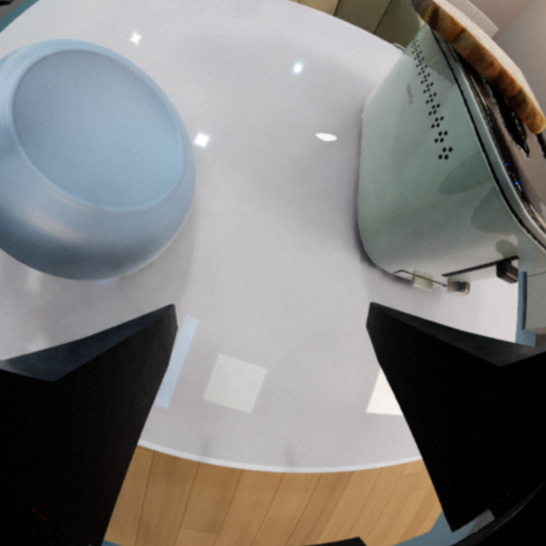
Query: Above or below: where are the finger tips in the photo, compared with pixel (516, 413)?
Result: In the photo, the finger tips are above pixel (516, 413).
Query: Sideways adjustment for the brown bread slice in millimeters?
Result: Best guess: 129 mm right.
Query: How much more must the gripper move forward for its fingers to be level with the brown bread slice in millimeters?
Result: About 56 mm along the axis.
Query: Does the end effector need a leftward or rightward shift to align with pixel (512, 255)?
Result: Right for pixel (512, 255).
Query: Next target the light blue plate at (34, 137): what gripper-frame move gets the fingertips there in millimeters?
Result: Travel 126 mm left, 80 mm up and 26 mm forward.
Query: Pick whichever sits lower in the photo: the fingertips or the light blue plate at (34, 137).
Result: The fingertips are lower in the photo.
